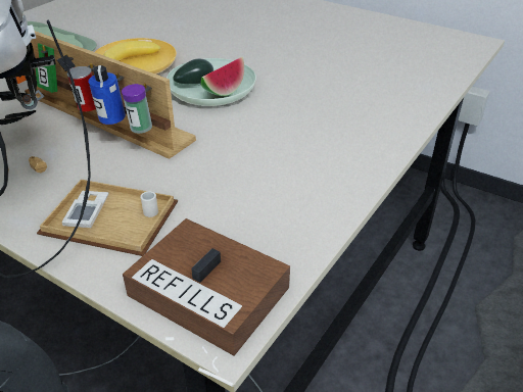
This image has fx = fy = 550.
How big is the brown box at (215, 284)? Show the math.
True size ≈ 18.6 cm
Edges: (151, 248), (267, 314)
Size in the image = √((267 - 151)² + (314 - 248)²) = 133 px
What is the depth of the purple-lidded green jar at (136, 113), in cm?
93.2
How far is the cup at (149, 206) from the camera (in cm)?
90.2
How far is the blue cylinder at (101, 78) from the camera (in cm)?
96.9
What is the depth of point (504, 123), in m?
1.94
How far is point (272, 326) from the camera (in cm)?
72.4
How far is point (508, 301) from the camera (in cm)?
168.6
